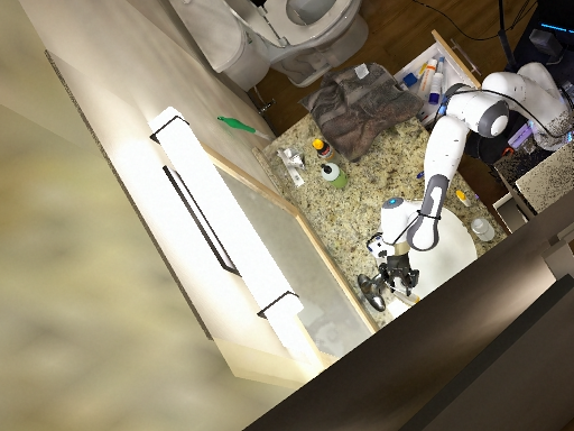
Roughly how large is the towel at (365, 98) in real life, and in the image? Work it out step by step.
True size: about 34.3 cm
Opposite edges: (325, 139), (390, 74)
Size in pixels = sqrt((390 - 325)^2 + (139 - 74)^2) = 92 px
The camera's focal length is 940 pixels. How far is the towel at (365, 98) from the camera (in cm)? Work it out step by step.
Distance from the camera = focal length * true size / size in pixels = 940 * 34.3 / 92 = 350.5 cm
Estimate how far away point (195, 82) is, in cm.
351.7
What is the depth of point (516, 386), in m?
2.359
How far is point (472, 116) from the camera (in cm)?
276.6
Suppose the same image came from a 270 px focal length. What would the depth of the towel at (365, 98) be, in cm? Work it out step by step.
Distance from the camera = focal length * true size / size in pixels = 270 * 34.3 / 92 = 100.7 cm
